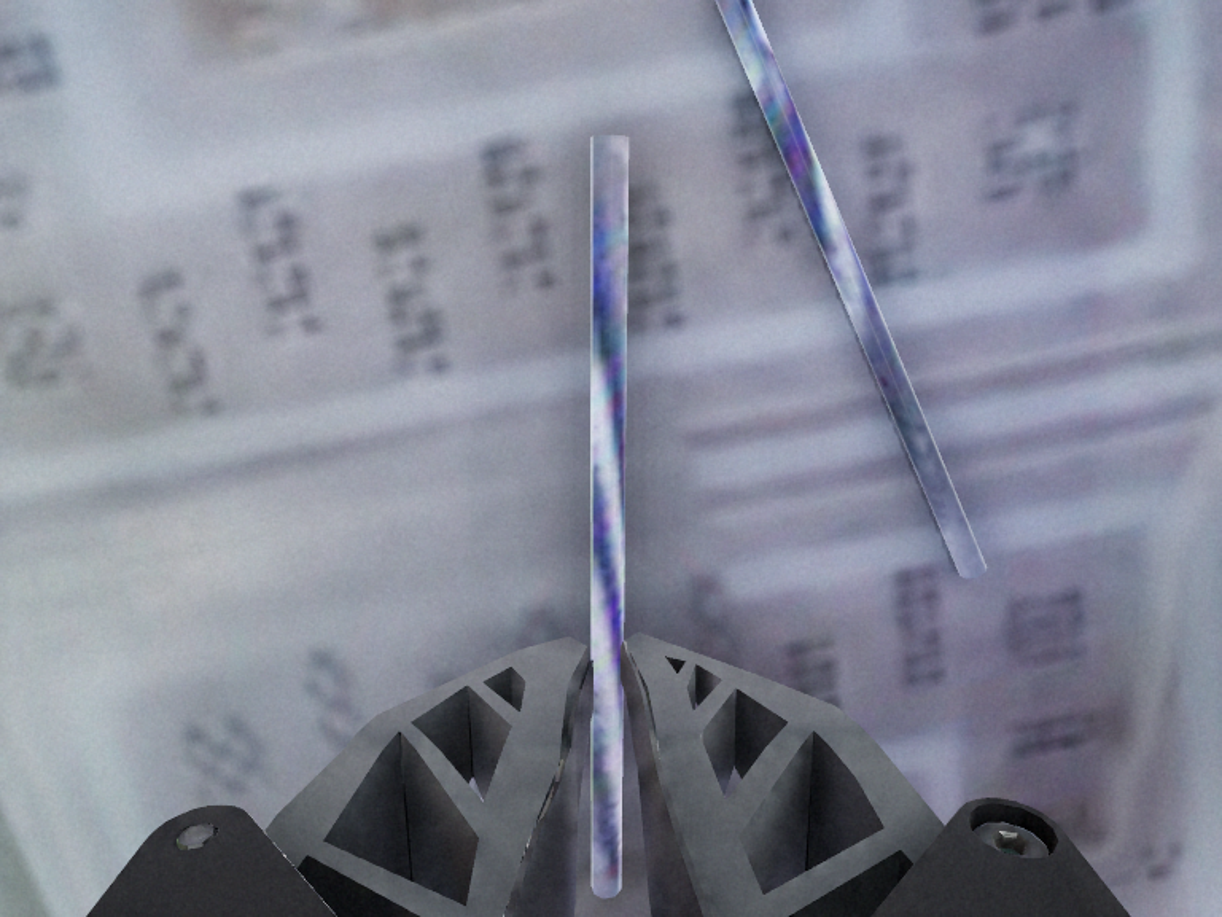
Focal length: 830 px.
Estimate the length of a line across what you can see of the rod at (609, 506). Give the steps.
Real span ≈ 11.1 cm
Endpoints: (609, 135), (609, 897)
Apparent span = 897 − 135 = 762 px
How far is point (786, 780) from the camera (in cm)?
7.8
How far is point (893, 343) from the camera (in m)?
0.14
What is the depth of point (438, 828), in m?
0.08
